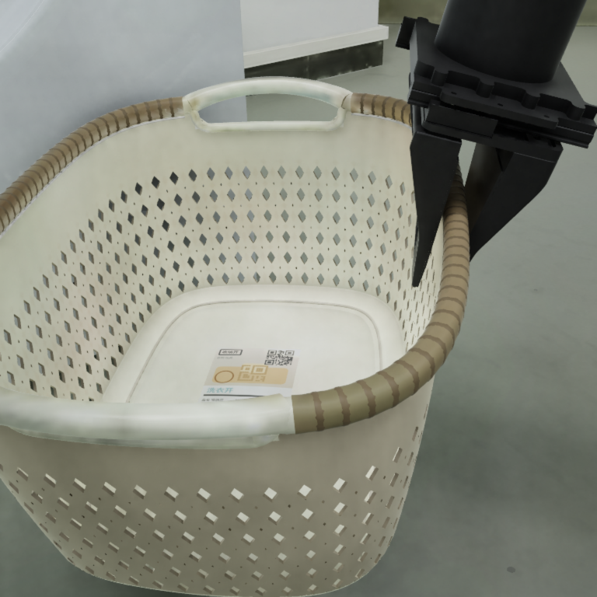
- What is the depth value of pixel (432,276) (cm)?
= 37.9
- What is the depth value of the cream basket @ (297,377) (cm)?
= 44.8
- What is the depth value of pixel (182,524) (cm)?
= 28.4
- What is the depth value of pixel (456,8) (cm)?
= 30.1
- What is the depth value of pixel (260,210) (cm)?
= 50.8
